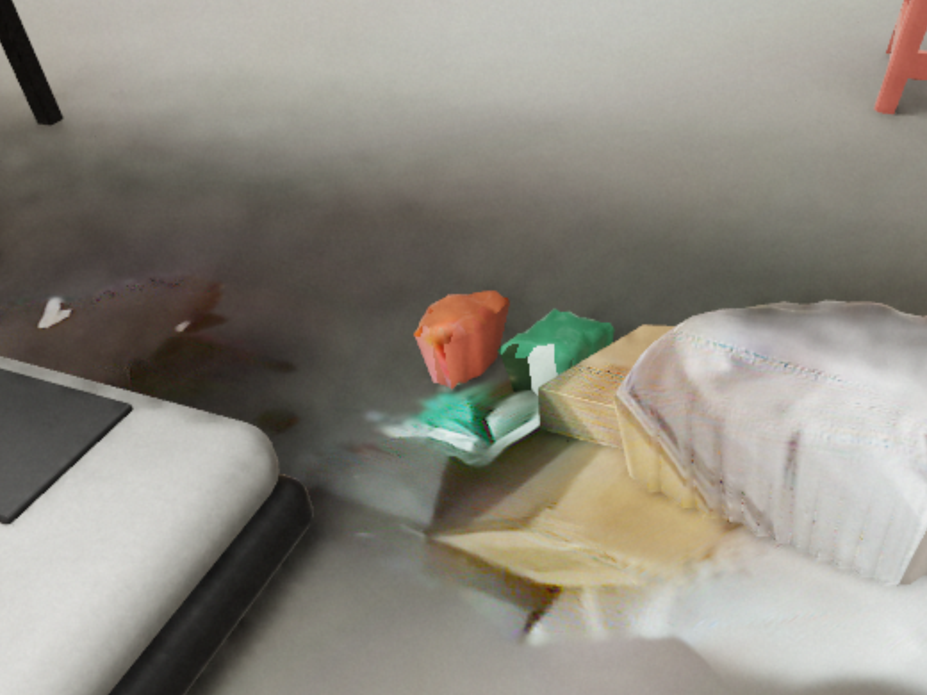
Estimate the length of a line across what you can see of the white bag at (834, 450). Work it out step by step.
Physical span ≈ 25.9 cm
Edge pixels: (796, 550), (891, 308)
Span in the image = √((891 - 796)² + (550 - 308)²) = 260 px
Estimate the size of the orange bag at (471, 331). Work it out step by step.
Physical span ≈ 12.4 cm
Edge pixels: (422, 356), (507, 313)
Span in the image = √((507 - 422)² + (356 - 313)²) = 95 px
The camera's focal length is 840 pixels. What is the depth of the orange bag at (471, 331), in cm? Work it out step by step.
Depth = focal length × physical span / span in the image = 840 × 12.4 / 95 = 109.6 cm
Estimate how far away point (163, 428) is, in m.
0.767
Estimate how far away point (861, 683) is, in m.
0.756
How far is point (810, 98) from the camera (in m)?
1.701
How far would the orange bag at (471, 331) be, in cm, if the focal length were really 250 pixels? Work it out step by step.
Depth = focal length × physical span / span in the image = 250 × 12.4 / 95 = 32.6 cm
